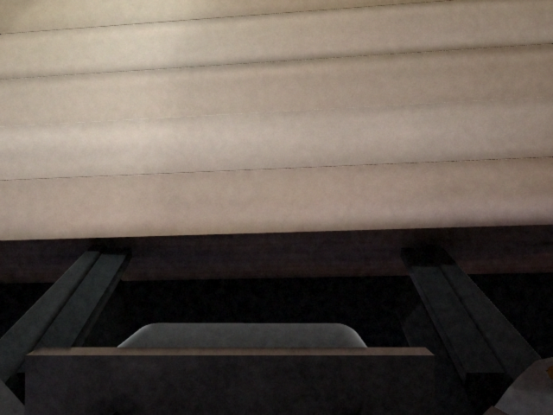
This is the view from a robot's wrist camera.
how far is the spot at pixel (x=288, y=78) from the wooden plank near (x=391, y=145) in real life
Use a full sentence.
The straight-line distance between the wooden plank near (x=391, y=145) and the spot at pixel (x=288, y=78) is 3.9 cm.
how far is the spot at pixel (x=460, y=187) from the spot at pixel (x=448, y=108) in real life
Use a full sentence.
The straight-line distance between the spot at pixel (x=448, y=108) and the spot at pixel (x=460, y=187) is 2.5 cm.
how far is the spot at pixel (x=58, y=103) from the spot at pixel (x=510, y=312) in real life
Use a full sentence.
The straight-line distance between the spot at pixel (x=510, y=312) and the spot at pixel (x=58, y=103) is 17.9 cm.
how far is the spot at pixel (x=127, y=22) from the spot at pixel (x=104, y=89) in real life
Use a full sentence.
The straight-line distance between the spot at pixel (x=104, y=89) and the spot at pixel (x=127, y=22) is 2.7 cm.
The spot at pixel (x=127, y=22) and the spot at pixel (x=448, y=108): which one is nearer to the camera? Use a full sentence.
Between the spot at pixel (x=448, y=108) and the spot at pixel (x=127, y=22), the nearer to the camera turns out to be the spot at pixel (x=448, y=108).
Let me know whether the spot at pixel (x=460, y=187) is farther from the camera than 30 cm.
no
